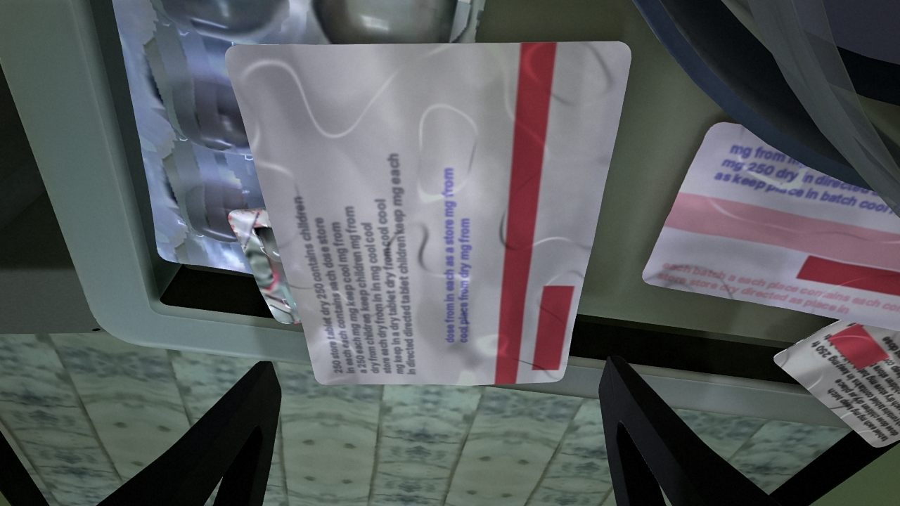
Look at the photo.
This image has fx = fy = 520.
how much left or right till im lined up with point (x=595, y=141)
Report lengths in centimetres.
3.0 centimetres to the right

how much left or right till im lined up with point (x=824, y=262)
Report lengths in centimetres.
8.9 centimetres to the right

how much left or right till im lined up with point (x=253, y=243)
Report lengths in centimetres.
4.3 centimetres to the left

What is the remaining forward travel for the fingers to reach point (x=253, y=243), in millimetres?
Roughly 14 millimetres

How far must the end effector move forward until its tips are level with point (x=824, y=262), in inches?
Roughly 0.4 inches

